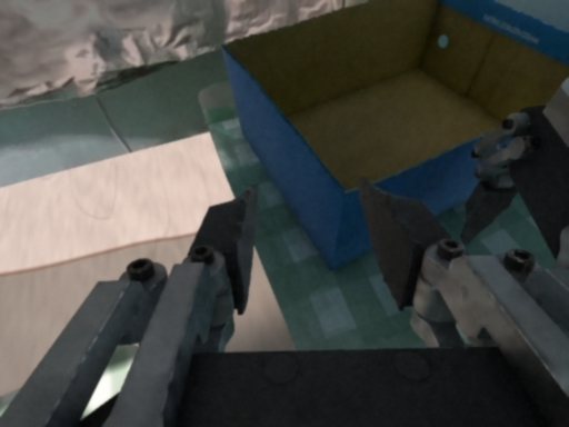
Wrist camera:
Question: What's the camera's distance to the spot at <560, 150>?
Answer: 5.4 inches.

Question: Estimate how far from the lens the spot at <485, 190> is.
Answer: 7.8 inches.

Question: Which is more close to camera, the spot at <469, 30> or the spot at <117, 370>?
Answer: The spot at <469, 30>.

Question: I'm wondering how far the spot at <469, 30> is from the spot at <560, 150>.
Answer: 14.0 inches.

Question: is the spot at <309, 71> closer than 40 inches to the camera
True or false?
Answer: True.

